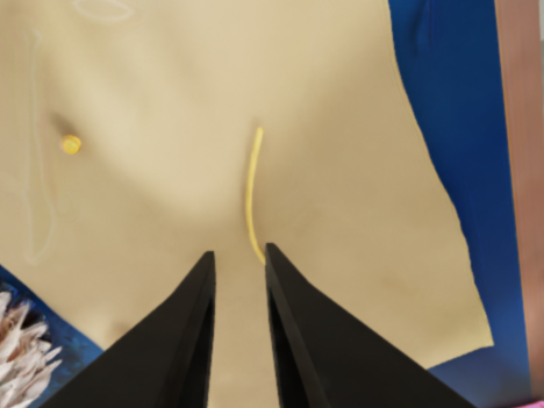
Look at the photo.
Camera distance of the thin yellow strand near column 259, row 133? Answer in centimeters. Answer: 11.9
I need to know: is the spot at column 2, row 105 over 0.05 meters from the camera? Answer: yes
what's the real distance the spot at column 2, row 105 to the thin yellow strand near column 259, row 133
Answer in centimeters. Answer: 9.7
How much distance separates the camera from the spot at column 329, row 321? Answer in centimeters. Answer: 6.4
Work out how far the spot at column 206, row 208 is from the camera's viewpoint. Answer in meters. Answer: 0.139
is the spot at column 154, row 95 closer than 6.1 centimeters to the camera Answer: no
